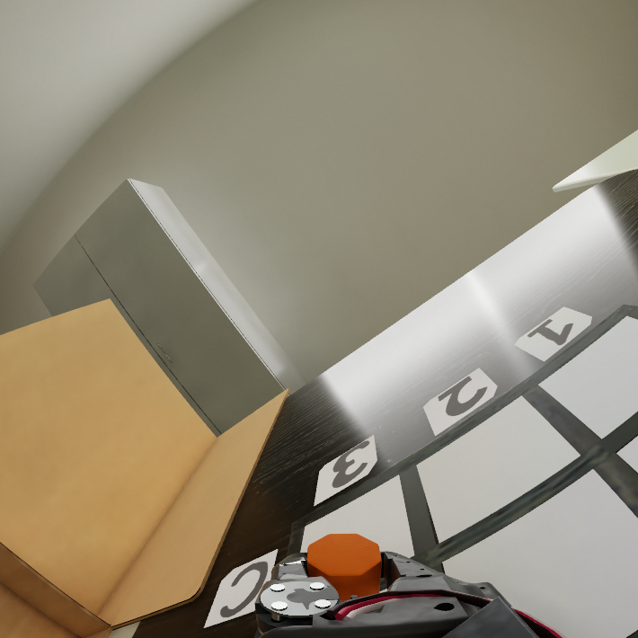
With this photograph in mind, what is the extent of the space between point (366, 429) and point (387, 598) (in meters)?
0.30

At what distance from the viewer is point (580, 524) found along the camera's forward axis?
133mm

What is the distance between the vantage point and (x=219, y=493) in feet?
1.52

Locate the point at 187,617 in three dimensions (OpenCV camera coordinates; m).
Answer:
(-0.107, 0.232, 0.250)

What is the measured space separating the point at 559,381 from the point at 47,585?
1.529ft

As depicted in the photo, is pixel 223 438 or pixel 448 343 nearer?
pixel 448 343

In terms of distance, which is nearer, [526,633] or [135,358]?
[526,633]

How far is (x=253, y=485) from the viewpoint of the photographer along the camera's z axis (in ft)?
1.41

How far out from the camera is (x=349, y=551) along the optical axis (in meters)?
0.14

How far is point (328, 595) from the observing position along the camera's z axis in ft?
0.26

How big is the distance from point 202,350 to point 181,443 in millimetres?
1426

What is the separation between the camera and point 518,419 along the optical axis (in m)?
0.23

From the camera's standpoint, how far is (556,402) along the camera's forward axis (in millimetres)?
219

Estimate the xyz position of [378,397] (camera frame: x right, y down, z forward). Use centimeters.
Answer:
(6.4, 8.4, 42.8)

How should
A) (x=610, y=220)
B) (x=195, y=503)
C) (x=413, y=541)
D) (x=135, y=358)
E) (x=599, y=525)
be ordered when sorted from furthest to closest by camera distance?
(x=135, y=358) > (x=195, y=503) > (x=610, y=220) > (x=413, y=541) > (x=599, y=525)

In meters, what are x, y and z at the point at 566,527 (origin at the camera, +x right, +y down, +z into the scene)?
(0.107, 0.087, 0.137)

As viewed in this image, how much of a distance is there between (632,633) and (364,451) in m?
0.27

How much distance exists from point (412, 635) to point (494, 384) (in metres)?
0.26

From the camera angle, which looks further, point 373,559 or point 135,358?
point 135,358

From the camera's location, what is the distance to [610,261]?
1.061ft

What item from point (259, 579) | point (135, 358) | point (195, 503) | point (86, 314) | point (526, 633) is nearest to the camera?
point (526, 633)

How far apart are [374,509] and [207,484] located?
0.36 m

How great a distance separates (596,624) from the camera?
88 millimetres
